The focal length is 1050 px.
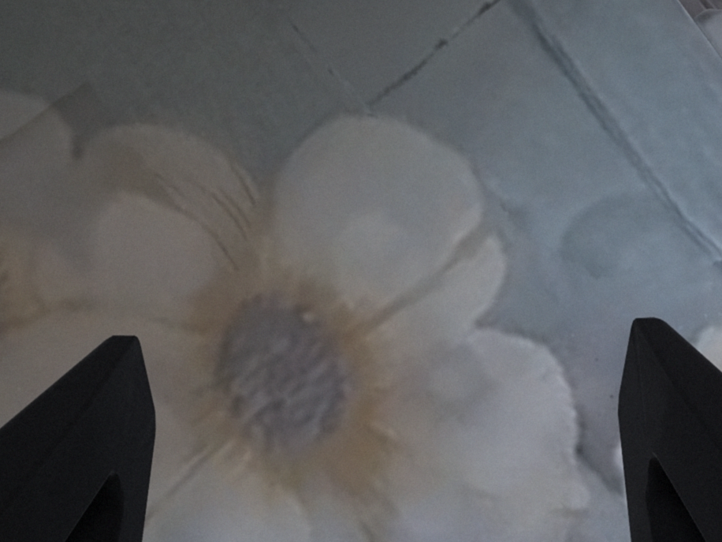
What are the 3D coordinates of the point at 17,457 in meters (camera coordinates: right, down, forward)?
(-0.028, 0.015, 0.087)

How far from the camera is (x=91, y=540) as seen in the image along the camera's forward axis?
0.11 meters

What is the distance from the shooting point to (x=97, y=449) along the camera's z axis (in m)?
0.10

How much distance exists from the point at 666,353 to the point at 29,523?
0.06 m

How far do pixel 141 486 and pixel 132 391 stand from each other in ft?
0.04

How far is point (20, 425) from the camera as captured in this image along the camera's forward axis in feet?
0.30

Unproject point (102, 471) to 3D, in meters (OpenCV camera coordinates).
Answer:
(-0.025, 0.019, 0.101)

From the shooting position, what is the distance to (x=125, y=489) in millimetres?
109

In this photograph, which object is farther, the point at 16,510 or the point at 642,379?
the point at 642,379

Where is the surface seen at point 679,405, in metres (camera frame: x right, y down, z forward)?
(0.028, 0.012, 0.091)

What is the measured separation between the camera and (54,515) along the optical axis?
3.54 inches

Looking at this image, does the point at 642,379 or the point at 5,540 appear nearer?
the point at 5,540

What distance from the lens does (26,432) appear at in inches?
3.60

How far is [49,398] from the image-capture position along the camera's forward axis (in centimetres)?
9.8

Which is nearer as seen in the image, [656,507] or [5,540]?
[5,540]

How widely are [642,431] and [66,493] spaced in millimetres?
56

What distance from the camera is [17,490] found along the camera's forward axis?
82 mm

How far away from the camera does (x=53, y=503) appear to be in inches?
3.52
